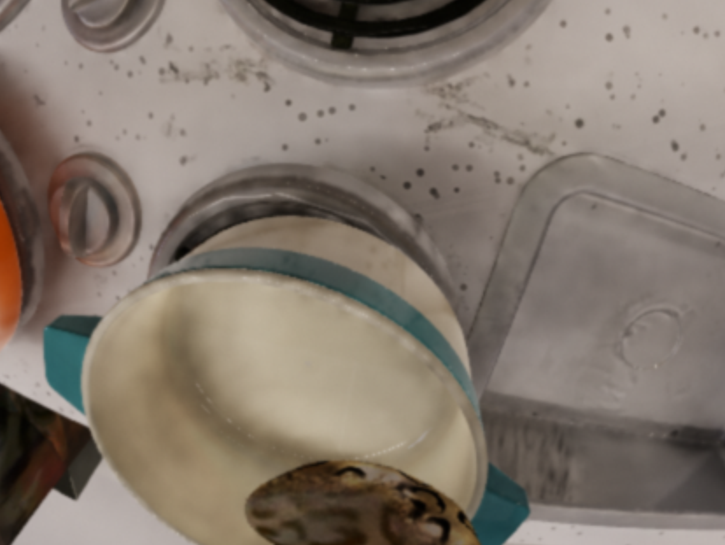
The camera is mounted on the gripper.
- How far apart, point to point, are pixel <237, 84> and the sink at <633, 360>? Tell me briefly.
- Just about 26.0cm.
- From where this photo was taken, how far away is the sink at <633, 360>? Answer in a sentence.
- I'd estimate 26.1cm.
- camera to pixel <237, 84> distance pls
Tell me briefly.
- 16.7cm.
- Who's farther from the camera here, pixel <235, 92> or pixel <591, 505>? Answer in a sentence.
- The farther one is pixel <591, 505>.
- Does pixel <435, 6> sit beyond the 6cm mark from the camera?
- Yep
